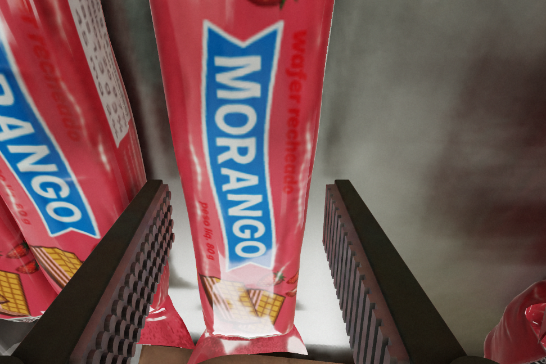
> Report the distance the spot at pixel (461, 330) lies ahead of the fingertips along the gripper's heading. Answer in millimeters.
64
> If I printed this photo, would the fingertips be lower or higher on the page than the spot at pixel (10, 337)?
higher
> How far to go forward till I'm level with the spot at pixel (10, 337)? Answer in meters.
0.05
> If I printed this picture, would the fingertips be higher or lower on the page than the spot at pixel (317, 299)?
higher
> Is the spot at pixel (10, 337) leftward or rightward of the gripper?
left
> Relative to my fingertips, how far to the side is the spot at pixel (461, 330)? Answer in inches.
right by 5
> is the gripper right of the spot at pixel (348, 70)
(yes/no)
no
